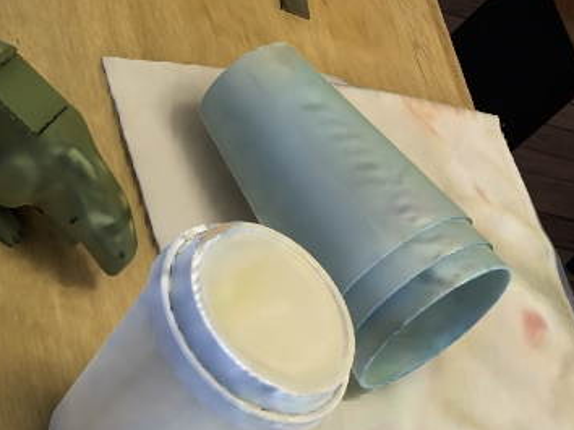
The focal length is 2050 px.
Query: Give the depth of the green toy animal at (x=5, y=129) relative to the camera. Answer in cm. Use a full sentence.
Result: Seen from the camera, the green toy animal at (x=5, y=129) lies at a depth of 86.3 cm.
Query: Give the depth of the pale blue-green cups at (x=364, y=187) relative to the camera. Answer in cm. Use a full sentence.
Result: Seen from the camera, the pale blue-green cups at (x=364, y=187) lies at a depth of 93.9 cm.
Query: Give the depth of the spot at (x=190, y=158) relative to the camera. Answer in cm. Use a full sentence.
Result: Seen from the camera, the spot at (x=190, y=158) lies at a depth of 99.2 cm.
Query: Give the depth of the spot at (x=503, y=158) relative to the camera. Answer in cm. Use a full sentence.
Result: Seen from the camera, the spot at (x=503, y=158) lies at a depth of 116.0 cm.
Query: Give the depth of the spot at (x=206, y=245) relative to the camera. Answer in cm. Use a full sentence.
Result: Seen from the camera, the spot at (x=206, y=245) lies at a depth of 77.7 cm.
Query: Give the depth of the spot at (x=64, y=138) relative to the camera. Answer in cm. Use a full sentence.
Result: Seen from the camera, the spot at (x=64, y=138) lies at a depth of 86.5 cm.
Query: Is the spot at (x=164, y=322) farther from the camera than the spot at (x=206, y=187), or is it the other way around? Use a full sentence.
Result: Of the spot at (x=164, y=322) and the spot at (x=206, y=187), the more remote from the camera is the spot at (x=206, y=187).
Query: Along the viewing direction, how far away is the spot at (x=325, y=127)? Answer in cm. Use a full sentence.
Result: The camera sees the spot at (x=325, y=127) at a depth of 95.7 cm.
